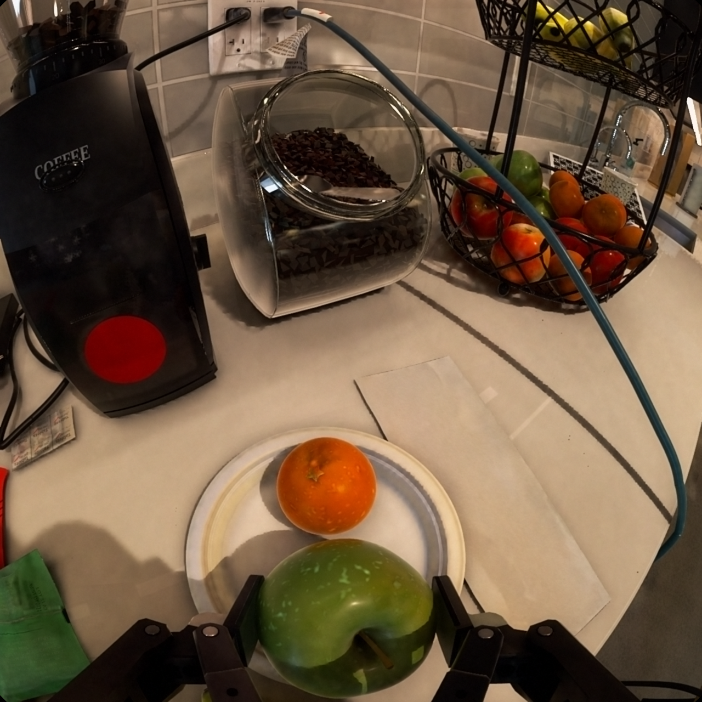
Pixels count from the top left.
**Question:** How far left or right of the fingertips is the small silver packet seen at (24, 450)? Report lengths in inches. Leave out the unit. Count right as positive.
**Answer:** -10.2

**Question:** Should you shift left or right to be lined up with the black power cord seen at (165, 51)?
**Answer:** left

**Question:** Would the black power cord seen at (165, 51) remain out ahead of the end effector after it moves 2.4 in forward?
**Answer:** no

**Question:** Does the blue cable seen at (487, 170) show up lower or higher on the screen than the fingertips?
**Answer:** higher

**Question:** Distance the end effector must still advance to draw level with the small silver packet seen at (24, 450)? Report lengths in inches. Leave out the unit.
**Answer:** 1.9

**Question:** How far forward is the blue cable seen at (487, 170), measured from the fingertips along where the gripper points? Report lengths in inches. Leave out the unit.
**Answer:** 2.8

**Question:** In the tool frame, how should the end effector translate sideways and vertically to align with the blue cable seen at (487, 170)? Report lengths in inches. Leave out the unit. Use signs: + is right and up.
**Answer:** +4.0, +9.6

